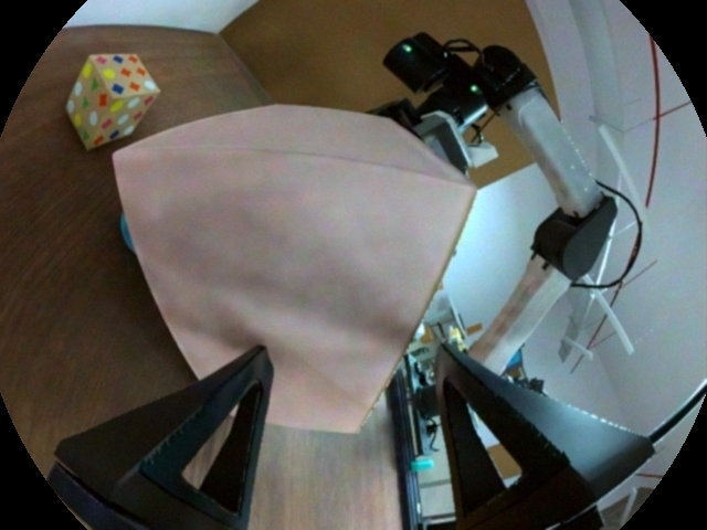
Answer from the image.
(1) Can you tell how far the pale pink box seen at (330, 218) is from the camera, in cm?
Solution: Estimated at 6.1 cm.
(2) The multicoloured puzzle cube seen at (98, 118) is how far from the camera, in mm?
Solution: About 99 mm from the camera.
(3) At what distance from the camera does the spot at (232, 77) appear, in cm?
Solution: Approximately 38.5 cm.
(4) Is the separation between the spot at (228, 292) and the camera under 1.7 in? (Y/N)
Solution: N
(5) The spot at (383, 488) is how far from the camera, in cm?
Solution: Its depth is about 26.9 cm.
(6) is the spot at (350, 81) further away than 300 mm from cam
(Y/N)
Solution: Y
